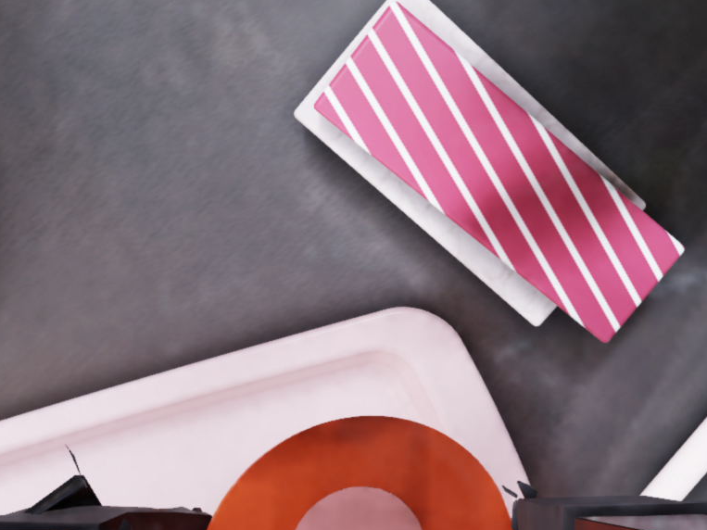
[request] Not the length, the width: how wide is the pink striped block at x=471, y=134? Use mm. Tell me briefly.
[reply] The true width of the pink striped block at x=471, y=134 is 35 mm.
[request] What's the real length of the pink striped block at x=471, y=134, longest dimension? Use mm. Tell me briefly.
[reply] The span of the pink striped block at x=471, y=134 along its longest direction is 78 mm.
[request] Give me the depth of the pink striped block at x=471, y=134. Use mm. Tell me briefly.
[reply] The pink striped block at x=471, y=134 appears at a camera distance of 172 mm.
